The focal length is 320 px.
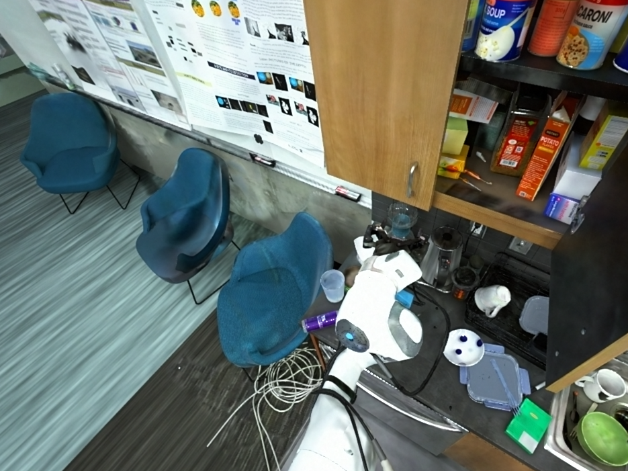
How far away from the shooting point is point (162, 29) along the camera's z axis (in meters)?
1.743

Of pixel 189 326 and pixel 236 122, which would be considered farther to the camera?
pixel 189 326

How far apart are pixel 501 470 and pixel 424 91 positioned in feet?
4.561

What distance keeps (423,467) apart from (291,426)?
0.720 metres

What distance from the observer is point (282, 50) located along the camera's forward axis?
135.3cm

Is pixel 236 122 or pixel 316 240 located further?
pixel 236 122

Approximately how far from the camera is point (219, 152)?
7.706ft

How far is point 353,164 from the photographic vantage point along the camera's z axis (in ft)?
2.996

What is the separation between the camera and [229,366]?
2.088 meters

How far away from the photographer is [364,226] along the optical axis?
1.913 metres

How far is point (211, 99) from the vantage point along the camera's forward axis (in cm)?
186.2

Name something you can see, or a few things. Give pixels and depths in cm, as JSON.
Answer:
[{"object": "cabinet door", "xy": [388, 39], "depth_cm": 61.1}, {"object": "lounge chair", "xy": [245, 318], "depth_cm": 180.9}, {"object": "green bowl", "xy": [614, 446], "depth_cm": 90.9}]

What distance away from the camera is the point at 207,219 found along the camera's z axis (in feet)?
7.693

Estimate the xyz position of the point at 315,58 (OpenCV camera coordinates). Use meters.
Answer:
(0.009, -0.409, 0.750)

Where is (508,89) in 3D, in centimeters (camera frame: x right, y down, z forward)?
(45.3, -34.0, 68.7)

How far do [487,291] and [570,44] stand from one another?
31.67 inches

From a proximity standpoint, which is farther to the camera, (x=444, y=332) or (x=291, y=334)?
(x=291, y=334)

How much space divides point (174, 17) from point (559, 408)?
223.6cm
